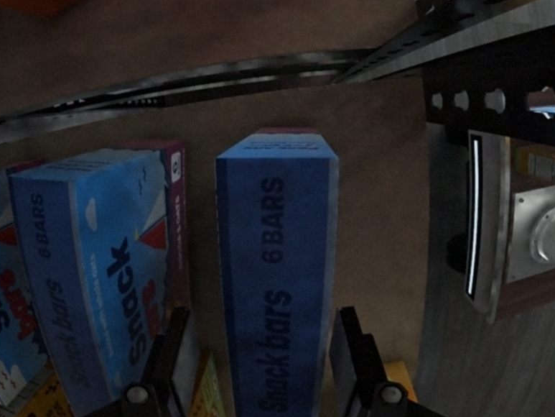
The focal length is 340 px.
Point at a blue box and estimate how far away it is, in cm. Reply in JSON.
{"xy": [291, 180], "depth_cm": 10.1}
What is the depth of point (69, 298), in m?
0.12
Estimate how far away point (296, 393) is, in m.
0.12
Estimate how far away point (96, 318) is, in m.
0.12
